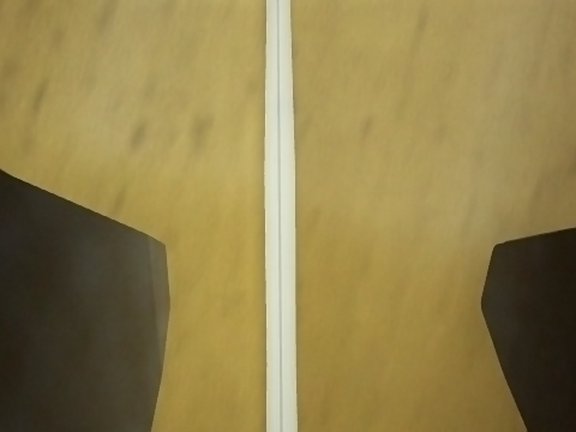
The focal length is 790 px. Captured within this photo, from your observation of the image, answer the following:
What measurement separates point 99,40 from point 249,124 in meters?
0.037

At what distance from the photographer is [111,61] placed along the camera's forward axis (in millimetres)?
168

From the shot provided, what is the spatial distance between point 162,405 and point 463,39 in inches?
3.98

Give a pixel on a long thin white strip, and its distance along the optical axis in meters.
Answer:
(276, 43), 0.163 meters

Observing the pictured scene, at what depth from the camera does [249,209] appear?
0.549ft

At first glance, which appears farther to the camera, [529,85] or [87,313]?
[529,85]

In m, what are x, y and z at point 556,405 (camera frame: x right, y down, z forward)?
(0.030, 0.021, 0.091)

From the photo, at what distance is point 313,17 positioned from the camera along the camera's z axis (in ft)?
0.559

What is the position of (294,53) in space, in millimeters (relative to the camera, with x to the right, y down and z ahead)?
(1, -35, 170)

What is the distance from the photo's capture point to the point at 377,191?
169 millimetres

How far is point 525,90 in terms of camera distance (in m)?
0.172

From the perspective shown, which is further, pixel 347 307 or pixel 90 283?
pixel 347 307

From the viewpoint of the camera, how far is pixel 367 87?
0.170 metres

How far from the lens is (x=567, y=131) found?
0.563 ft

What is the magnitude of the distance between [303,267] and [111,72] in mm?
59

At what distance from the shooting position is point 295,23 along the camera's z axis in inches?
6.70
